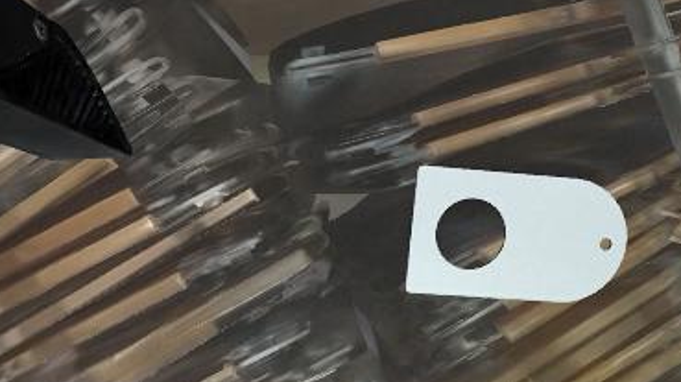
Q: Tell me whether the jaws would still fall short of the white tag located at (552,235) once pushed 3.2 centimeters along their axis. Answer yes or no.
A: yes
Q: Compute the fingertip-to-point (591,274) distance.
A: about 18.3 centimeters
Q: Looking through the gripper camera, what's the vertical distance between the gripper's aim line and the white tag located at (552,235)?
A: 1.4 centimeters up
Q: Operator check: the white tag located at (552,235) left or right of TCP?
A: right
